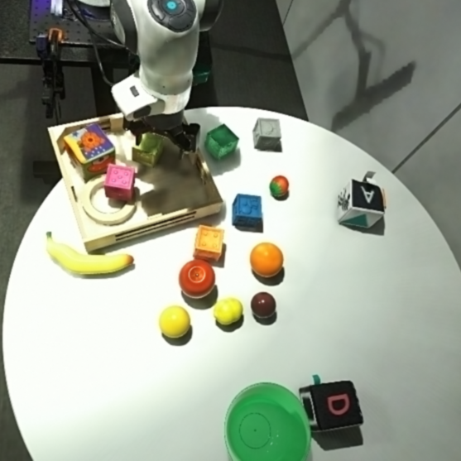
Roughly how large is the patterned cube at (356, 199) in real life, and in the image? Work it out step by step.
True size ≈ 10.5 cm
Edges: (337, 199), (385, 199)
Size in pixels = 385 - 337 = 48 px
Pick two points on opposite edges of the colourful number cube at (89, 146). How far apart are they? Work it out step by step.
True size ≈ 9.9 cm
Edges: (80, 129), (102, 172)
Size in pixels = √((102 - 80)² + (172 - 129)²) = 48 px
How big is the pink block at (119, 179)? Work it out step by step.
True size ≈ 7.0 cm
Edges: (116, 198), (122, 166)
Size in pixels = √((122 - 116)² + (198 - 166)²) = 33 px
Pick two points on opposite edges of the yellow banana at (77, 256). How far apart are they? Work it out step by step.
True size ≈ 14.9 cm
Edges: (45, 247), (120, 268)
Size in pixels = √((120 - 45)² + (268 - 247)²) = 78 px
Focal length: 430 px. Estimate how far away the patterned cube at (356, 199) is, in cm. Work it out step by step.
Depth = focal length × true size / size in pixels = 430 × 10.5 / 48 = 94.1 cm
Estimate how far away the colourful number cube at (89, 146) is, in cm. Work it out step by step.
Depth = focal length × true size / size in pixels = 430 × 9.9 / 48 = 88.7 cm
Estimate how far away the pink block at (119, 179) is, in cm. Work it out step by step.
Depth = focal length × true size / size in pixels = 430 × 7.0 / 33 = 91.2 cm
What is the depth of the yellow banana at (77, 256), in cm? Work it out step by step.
Depth = focal length × true size / size in pixels = 430 × 14.9 / 78 = 82.1 cm
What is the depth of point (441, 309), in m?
0.945
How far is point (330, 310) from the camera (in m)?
0.900
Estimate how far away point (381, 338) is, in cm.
89.3
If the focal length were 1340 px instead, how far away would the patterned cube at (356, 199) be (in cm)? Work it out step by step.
Depth = focal length × true size / size in pixels = 1340 × 10.5 / 48 = 293.1 cm
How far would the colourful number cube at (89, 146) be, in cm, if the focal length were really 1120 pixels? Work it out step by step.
Depth = focal length × true size / size in pixels = 1120 × 9.9 / 48 = 231.0 cm
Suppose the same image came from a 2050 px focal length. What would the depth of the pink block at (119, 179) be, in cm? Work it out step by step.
Depth = focal length × true size / size in pixels = 2050 × 7.0 / 33 = 434.8 cm
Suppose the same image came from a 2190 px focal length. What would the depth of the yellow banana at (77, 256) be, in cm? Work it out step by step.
Depth = focal length × true size / size in pixels = 2190 × 14.9 / 78 = 418.3 cm
